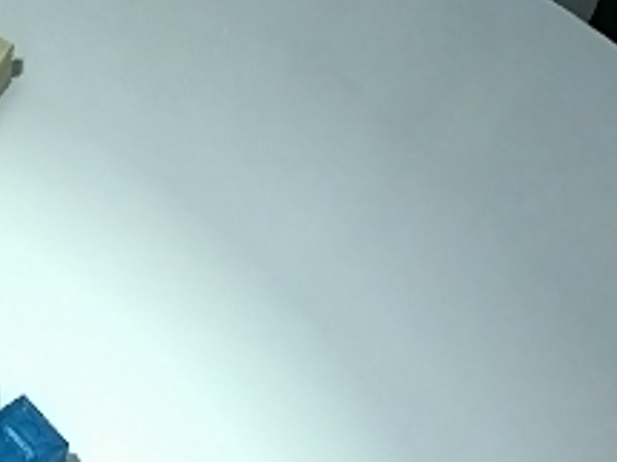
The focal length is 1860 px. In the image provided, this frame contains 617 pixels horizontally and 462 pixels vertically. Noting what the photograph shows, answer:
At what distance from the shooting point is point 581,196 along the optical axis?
1618mm

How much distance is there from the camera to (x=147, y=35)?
64.27 inches

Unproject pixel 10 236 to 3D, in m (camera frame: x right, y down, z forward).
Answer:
(-0.241, 0.005, 1.491)

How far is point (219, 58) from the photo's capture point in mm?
1632

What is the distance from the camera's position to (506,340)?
1.522 meters

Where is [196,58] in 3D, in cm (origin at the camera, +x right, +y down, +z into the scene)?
(-9.8, -15.1, 162.8)

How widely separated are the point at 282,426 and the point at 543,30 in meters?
0.497

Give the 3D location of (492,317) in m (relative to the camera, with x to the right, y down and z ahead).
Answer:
(0.150, 0.070, 1.532)

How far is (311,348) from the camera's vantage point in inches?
58.42

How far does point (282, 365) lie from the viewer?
1470mm

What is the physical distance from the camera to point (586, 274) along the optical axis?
157.3 centimetres

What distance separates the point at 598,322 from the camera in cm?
154.8

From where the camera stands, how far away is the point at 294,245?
5.040ft
